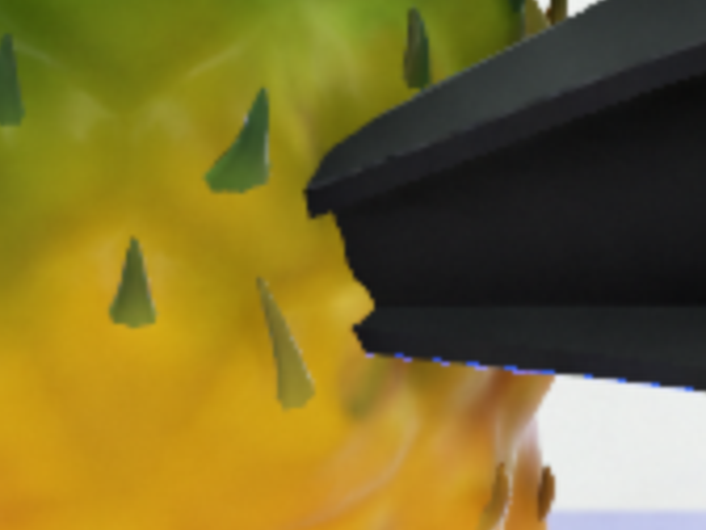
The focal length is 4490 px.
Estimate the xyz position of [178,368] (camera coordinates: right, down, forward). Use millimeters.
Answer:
(-14, 8, 357)

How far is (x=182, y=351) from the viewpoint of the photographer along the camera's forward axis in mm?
356

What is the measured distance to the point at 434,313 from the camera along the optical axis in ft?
1.202

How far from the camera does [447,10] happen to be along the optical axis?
1.215 feet

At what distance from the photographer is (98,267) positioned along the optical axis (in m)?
0.354

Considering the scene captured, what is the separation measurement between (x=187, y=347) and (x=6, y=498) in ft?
0.066

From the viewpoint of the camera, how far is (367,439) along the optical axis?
36.7 cm

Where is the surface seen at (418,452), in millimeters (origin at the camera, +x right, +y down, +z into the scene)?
(5, 16, 375)

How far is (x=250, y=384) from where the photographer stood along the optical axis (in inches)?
14.20

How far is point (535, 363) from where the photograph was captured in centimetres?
36.4

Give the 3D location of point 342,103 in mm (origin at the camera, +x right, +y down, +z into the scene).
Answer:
(-1, -13, 360)

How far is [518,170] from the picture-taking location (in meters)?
0.362

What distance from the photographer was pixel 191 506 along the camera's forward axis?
36.4 cm

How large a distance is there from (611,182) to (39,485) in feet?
0.171
